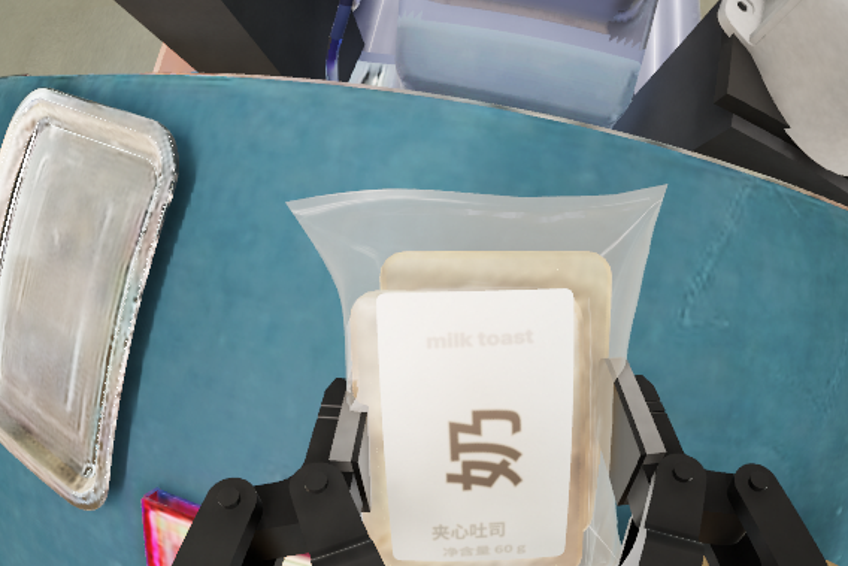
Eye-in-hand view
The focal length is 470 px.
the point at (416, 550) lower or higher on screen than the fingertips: Lower
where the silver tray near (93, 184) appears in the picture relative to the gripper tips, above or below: Above
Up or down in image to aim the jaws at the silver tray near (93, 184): Up
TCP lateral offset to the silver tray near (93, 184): Left 25 centimetres
